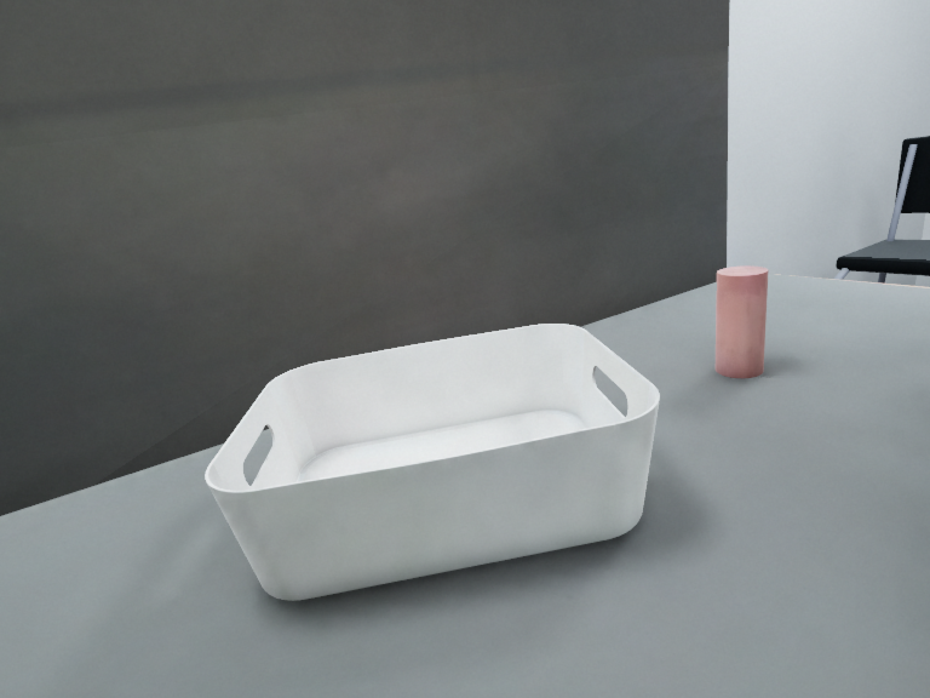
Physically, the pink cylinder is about 11.0 cm in length.
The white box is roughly 24.9 cm across.
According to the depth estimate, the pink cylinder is 49.5 cm from the camera.
